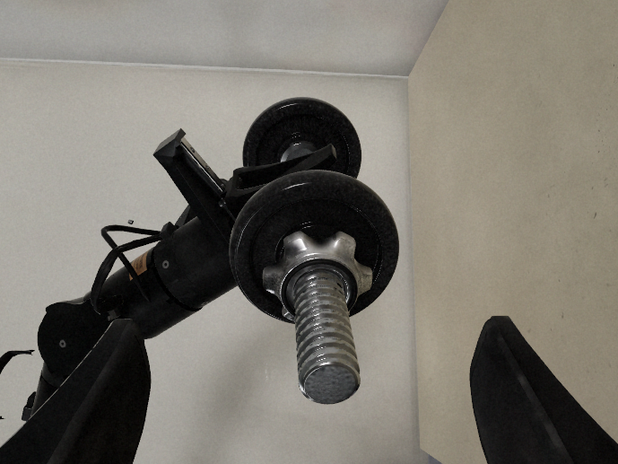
The silver dumbbell bar at (x=318, y=311) from the silver star nut at (x=352, y=273), distance, in m?
0.038 m
How far from the camera would you say the silver star nut at (x=352, y=273) is, in m?
0.259 m
Give the depth of the silver dumbbell bar at (x=318, y=311) relative to the camera. Measure in m.
0.228 m
From the camera, how far is the spot at pixel (x=374, y=87), in m?
1.076 m
which one closer to camera, the spot at pixel (x=457, y=328) or the spot at pixel (x=134, y=124)?
the spot at pixel (x=457, y=328)
